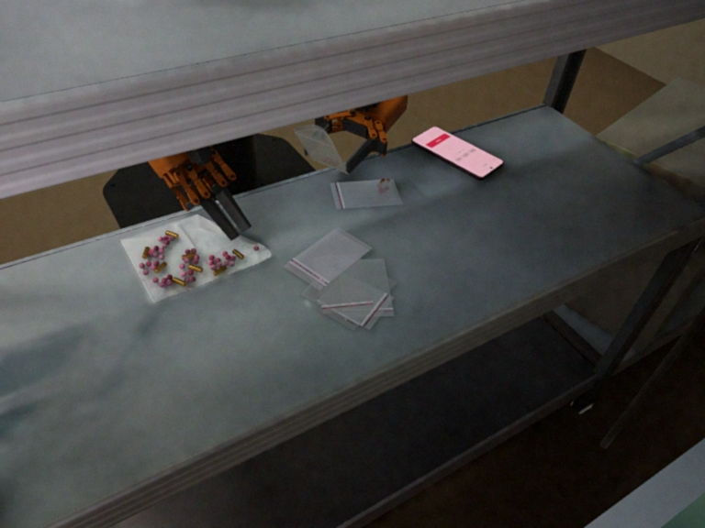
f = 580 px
Q1. For the empty zip bag at (x=336, y=255) and the phone at (x=471, y=166), which is farther from the camera? Answer in JSON.
A1. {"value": "phone"}

Q2. Ranking the filled zip bag at (x=363, y=192) and the spot at (x=393, y=440) by distance from the camera, which comes out farther? Answer in JSON.
A2. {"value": "spot at (x=393, y=440)"}

Q3. Say whether the clear zip bag at (x=321, y=145) is located less than 40 inches from the camera that shot this. Answer in JSON.
A3. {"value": true}

Q4. What is the distance between the camera and the spot at (x=580, y=369), in inches? Answer in JSON.
A4. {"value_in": 52.0}

Q5. Camera distance of the spot at (x=398, y=142), in inches? Answer in JSON.
A5. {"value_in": 88.0}

Q6. Compared to the spot at (x=95, y=256), how much farther from the lens is the spot at (x=684, y=151), in inches? Answer in JSON.
A6. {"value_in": 14.2}

